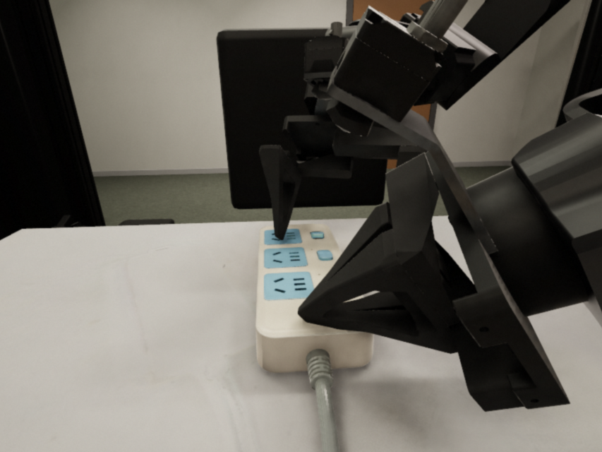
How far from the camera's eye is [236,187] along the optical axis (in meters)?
0.88

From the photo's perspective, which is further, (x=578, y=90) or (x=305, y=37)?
(x=578, y=90)

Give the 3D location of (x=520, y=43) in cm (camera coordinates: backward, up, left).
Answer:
(-53.2, 29.5, -35.4)

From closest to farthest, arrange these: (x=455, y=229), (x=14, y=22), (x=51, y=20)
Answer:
(x=455, y=229) → (x=51, y=20) → (x=14, y=22)

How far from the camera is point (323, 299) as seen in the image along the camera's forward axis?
165 millimetres

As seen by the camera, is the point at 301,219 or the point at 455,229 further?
the point at 301,219

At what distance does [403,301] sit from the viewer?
0.487 feet

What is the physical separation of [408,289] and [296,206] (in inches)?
31.12

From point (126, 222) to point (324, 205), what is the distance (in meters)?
0.51

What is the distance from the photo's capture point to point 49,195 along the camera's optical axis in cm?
156.5

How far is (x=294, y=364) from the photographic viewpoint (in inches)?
7.21

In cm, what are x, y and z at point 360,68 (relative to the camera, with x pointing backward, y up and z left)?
(-9.3, 4.5, -1.7)

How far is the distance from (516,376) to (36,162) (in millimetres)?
1950

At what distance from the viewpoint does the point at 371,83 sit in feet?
0.31

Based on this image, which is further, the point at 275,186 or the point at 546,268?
the point at 275,186

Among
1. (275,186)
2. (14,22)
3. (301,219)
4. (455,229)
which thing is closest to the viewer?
(455,229)

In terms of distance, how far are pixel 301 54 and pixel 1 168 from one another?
4.693 feet

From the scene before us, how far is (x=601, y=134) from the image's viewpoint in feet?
0.33

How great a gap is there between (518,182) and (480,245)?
0.110 ft

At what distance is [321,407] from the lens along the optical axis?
6.05 inches

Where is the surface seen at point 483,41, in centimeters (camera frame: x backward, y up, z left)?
(-54.1, 30.4, -30.1)

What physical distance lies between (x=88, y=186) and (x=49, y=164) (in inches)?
19.10

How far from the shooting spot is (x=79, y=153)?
1.25 meters
